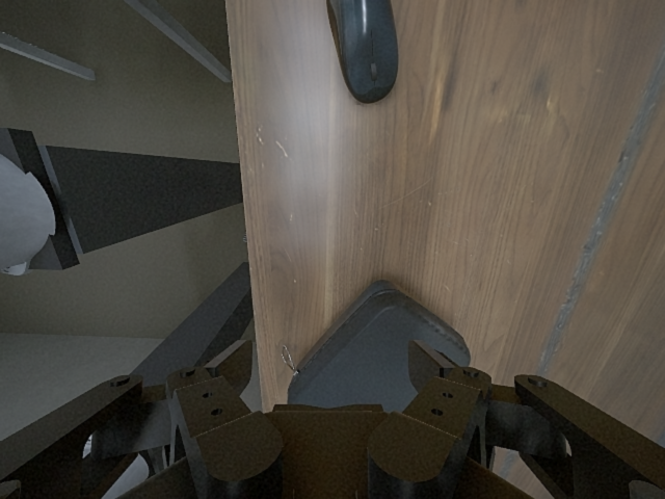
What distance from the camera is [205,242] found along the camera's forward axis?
48.24 inches

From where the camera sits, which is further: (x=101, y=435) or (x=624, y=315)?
(x=624, y=315)

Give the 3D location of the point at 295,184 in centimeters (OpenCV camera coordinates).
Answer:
(-4.6, -8.2, 28.8)

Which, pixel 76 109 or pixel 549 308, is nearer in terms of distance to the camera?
pixel 549 308

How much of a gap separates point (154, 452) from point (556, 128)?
0.847m

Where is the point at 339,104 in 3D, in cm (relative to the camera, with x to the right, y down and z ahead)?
(0.8, -16.4, 25.9)

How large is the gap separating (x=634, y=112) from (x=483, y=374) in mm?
393

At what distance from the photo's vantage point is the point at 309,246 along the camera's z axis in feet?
1.029

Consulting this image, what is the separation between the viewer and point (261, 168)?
0.925 ft

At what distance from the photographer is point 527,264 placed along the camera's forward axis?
0.319 meters

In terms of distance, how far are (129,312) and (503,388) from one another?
184.2 cm

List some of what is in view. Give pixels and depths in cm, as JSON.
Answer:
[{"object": "black computer mouse", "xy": [356, 43], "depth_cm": 21.2}]

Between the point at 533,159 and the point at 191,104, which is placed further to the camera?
the point at 191,104

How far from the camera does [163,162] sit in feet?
1.542

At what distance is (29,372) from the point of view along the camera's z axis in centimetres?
117.5

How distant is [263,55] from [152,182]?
1.134 feet

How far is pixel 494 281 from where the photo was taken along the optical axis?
0.327 metres

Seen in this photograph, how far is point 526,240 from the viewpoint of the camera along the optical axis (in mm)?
308
